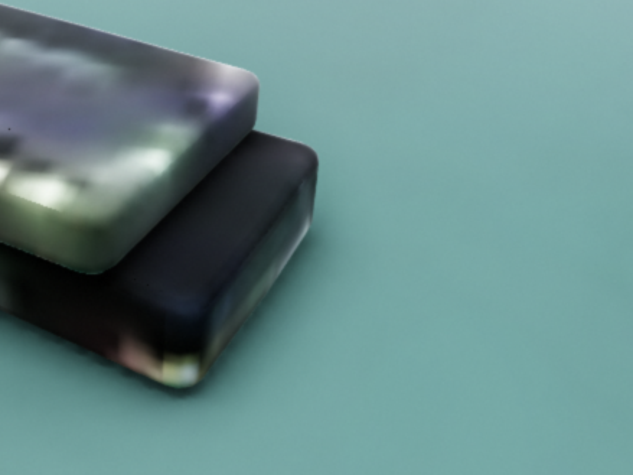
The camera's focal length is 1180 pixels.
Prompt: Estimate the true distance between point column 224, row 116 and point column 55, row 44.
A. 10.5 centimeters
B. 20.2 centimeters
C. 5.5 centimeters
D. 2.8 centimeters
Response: D. 2.8 centimeters

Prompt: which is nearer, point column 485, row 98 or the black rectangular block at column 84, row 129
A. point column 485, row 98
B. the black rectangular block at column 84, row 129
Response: B. the black rectangular block at column 84, row 129

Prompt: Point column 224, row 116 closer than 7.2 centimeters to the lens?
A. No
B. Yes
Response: A. No

